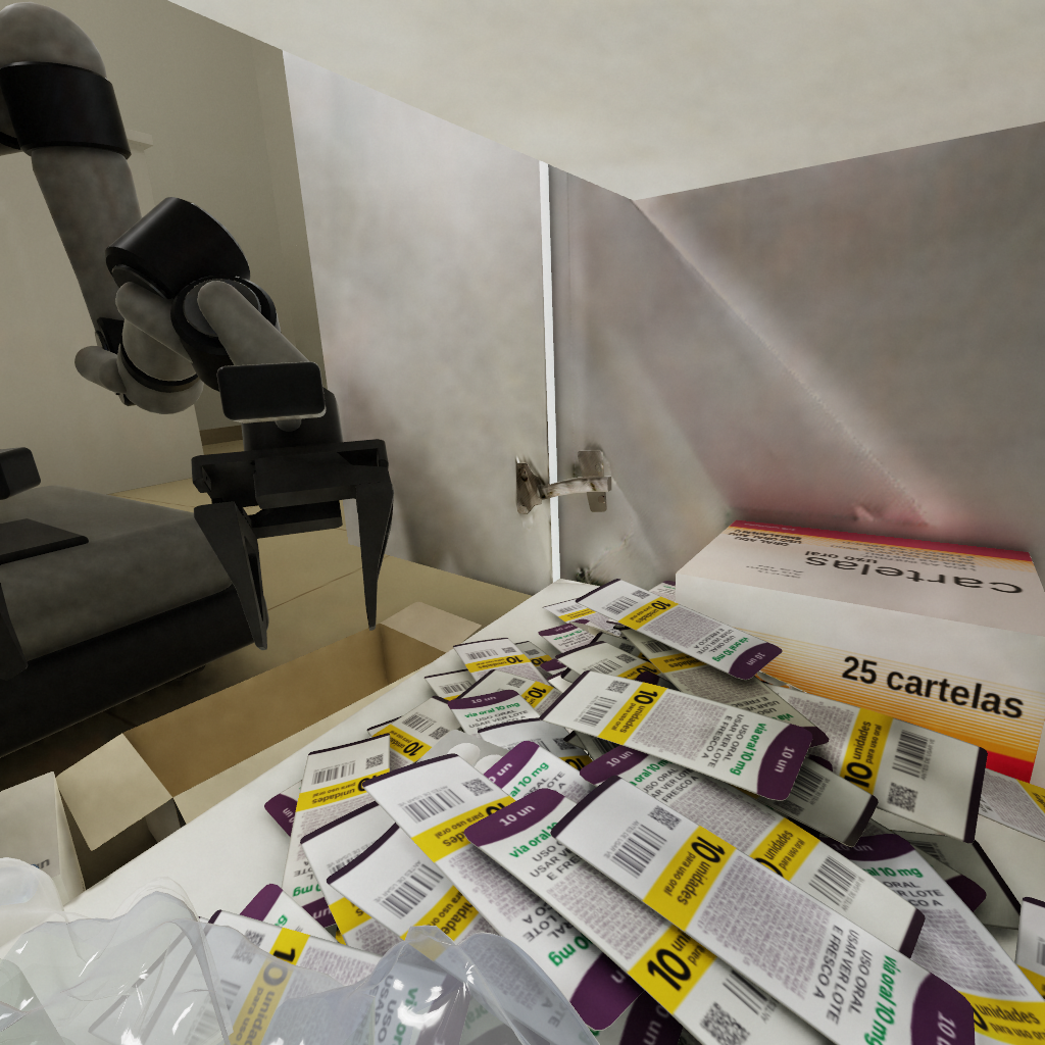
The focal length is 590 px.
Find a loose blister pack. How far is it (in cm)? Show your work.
Pixel: (715, 748)
Edge pixels: (567, 687), (800, 768)
Span in pixels = √((800 - 567)² + (768 - 687)²) = 247 px
Actual span ≈ 10.2 cm
Depth = focal length × actual span / span in pixels = 590 × 10.2 / 247 = 24.4 cm
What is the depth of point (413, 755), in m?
0.293
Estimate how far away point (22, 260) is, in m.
1.507
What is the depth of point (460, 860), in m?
0.170
